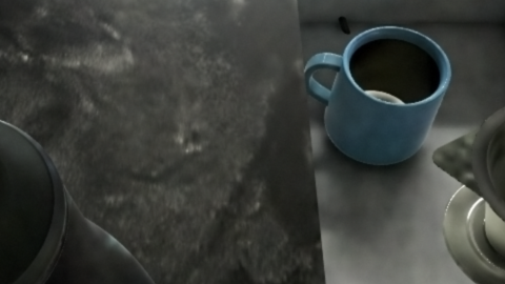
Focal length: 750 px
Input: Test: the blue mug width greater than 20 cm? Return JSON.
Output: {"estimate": false}
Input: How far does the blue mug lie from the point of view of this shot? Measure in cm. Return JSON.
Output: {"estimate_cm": 57.9}
